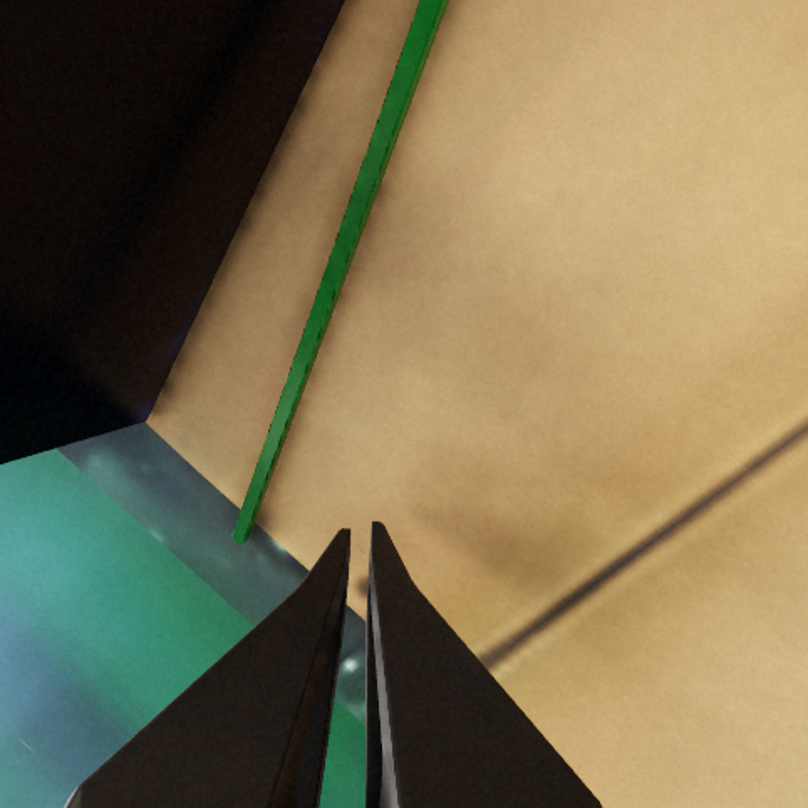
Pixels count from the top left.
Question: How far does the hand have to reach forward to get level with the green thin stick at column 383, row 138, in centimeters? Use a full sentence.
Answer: The axial distance from the jaws to the green thin stick at column 383, row 138 is 3 cm.

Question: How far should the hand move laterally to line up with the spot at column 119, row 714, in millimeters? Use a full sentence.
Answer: The lateral move that lines the hand up with the spot at column 119, row 714 is 142 mm left.

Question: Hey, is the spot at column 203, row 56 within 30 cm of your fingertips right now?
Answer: yes

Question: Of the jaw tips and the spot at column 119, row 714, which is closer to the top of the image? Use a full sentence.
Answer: The jaw tips are closer to the top edge than the spot at column 119, row 714.

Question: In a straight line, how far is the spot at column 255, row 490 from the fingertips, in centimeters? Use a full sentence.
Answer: The gap between the jaw tips and the spot at column 255, row 490 is about 5 cm.

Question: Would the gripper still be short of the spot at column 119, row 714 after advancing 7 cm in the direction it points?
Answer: no

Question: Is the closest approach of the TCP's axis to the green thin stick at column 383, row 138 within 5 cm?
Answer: no

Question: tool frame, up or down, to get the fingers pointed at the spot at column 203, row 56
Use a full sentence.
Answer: To aim directly at the spot at column 203, row 56, the end effector must shift, in its own frame, up.

